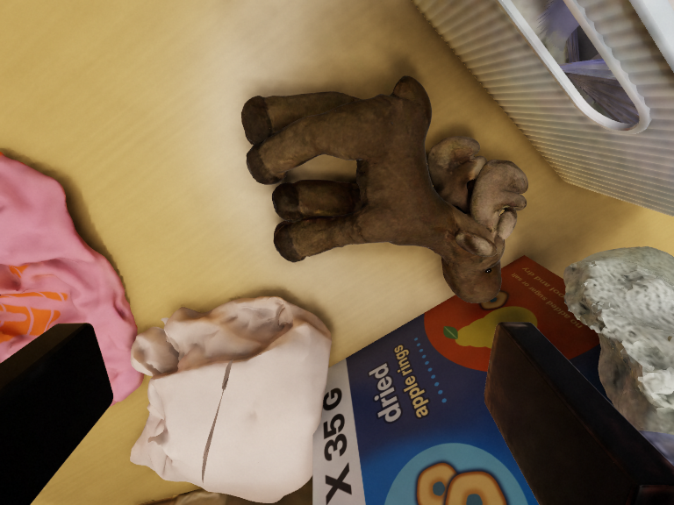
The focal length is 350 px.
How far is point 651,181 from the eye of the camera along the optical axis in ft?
0.608

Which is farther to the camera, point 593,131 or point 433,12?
point 433,12

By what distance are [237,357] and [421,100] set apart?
9.15 inches

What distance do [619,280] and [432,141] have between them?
15.5 cm

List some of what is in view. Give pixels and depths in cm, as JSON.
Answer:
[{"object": "pale pink cloth", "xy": [273, 373], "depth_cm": 27.3}, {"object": "brown plush animal", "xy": [375, 126], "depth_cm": 21.4}]

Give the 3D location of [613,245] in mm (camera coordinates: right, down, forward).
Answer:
(254, -6, 319)

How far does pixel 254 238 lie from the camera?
0.292m

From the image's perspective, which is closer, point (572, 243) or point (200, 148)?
point (200, 148)

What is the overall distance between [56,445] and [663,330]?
0.680 feet

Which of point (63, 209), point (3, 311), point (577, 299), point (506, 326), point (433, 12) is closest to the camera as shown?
point (506, 326)

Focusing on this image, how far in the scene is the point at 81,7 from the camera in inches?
8.89

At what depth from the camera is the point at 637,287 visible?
0.564 feet

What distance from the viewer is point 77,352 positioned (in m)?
0.070

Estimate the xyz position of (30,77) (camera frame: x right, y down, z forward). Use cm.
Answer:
(-21.1, -12.0, 23.8)

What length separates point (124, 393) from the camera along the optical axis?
0.322m

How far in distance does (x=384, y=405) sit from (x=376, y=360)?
51mm

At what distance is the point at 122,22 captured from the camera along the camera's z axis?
9.07 inches

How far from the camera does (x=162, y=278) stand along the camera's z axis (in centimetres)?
30.0
